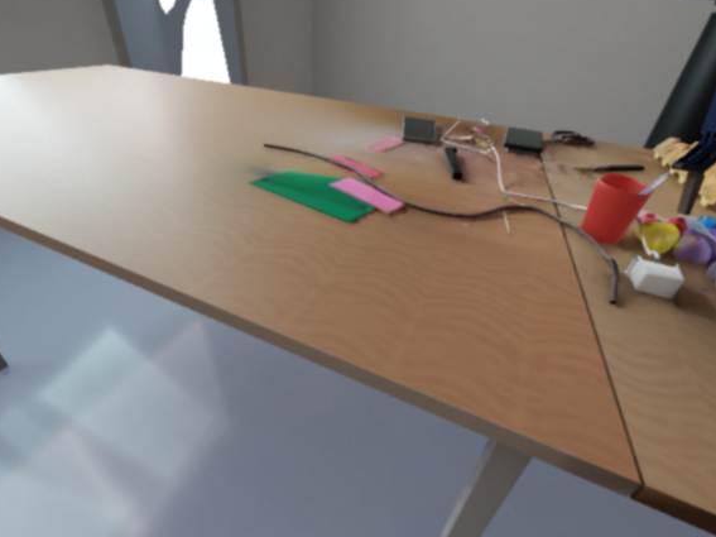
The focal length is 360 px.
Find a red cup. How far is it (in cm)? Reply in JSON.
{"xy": [602, 214], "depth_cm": 44.1}
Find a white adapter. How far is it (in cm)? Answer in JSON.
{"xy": [643, 277], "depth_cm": 37.3}
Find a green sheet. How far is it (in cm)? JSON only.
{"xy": [297, 183], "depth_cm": 52.1}
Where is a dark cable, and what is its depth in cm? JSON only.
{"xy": [614, 267], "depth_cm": 39.1}
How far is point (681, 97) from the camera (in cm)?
93.4
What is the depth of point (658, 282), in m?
0.370
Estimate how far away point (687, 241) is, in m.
0.433
